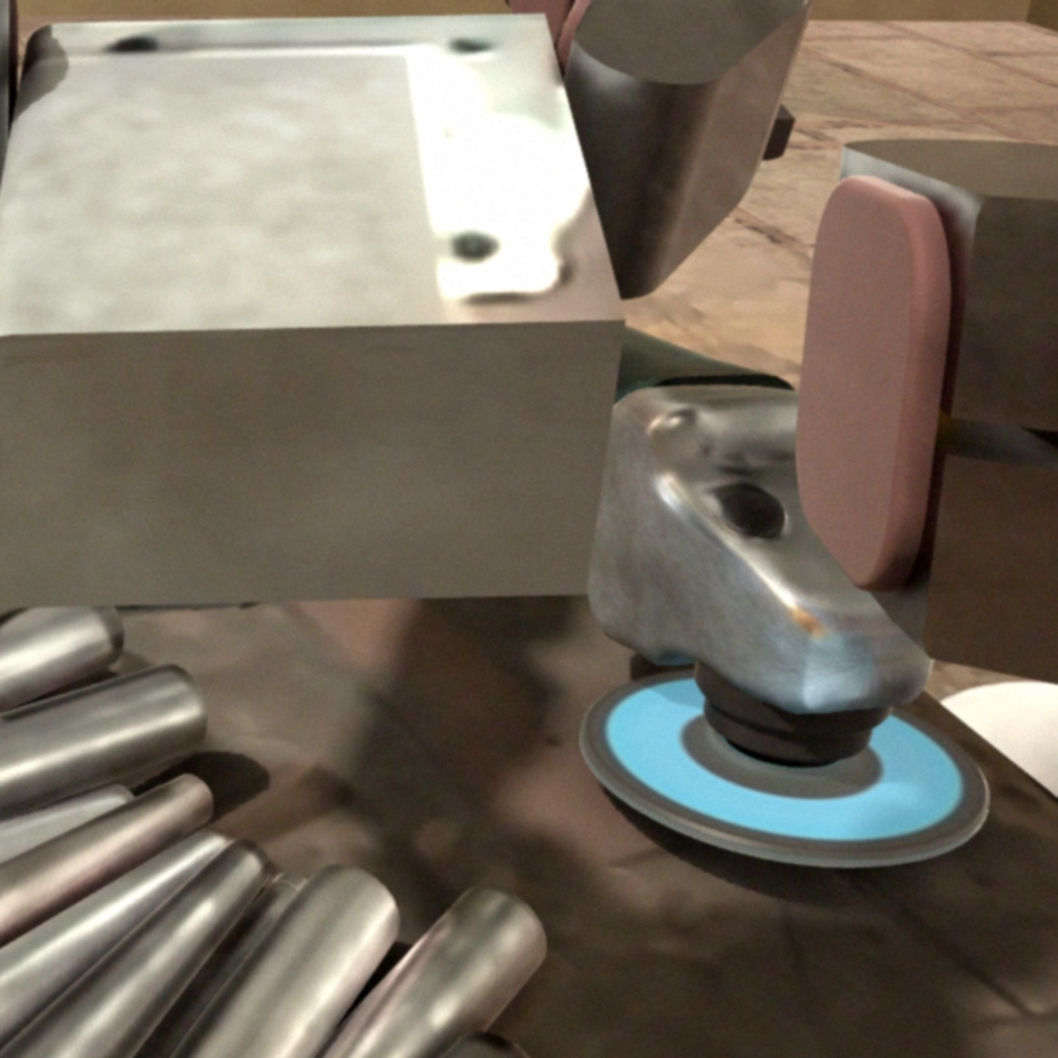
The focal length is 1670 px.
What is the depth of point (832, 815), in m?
0.396
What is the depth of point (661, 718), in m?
0.440
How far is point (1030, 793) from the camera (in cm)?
44.2
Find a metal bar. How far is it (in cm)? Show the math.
Location: (346, 949)
Endpoints: (237, 968), (330, 1035)
Apparent size = √((330 − 237)² + (1035 − 968)²) = 115 px
Physical size ≈ 2.2 cm
Distance = focal length × physical size ÷ apparent size = 1670 × 2.2 ÷ 115 = 31.9 cm
